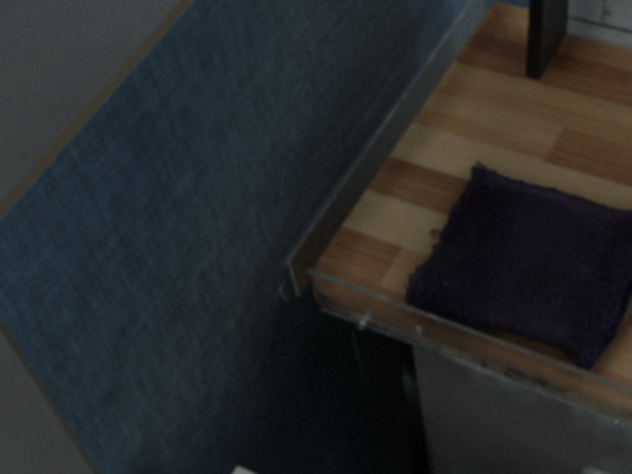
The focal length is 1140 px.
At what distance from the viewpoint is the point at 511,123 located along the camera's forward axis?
0.697 meters

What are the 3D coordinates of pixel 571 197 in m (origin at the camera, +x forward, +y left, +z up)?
(0.639, -0.143, 0.022)

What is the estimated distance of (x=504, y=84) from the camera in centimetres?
71.8

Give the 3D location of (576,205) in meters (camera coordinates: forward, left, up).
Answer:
(0.635, -0.145, 0.018)

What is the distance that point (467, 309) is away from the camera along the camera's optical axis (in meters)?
0.598

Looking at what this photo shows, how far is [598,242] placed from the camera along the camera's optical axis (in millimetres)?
617

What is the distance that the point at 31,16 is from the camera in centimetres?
168.1

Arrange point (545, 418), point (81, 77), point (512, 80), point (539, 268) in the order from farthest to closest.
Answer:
point (81, 77) → point (512, 80) → point (545, 418) → point (539, 268)

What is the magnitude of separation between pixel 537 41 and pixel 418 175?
0.110 metres

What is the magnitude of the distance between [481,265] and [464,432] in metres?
0.153

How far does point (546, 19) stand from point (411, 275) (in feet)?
0.614

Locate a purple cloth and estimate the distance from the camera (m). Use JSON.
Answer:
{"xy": [473, 275], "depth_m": 0.614}

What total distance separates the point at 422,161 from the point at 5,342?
0.765 m

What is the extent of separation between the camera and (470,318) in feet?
1.955

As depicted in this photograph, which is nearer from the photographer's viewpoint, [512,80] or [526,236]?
[526,236]

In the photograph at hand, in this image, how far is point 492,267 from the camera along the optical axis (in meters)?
0.615

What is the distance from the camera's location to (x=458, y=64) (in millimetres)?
736

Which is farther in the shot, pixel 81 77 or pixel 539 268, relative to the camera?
pixel 81 77
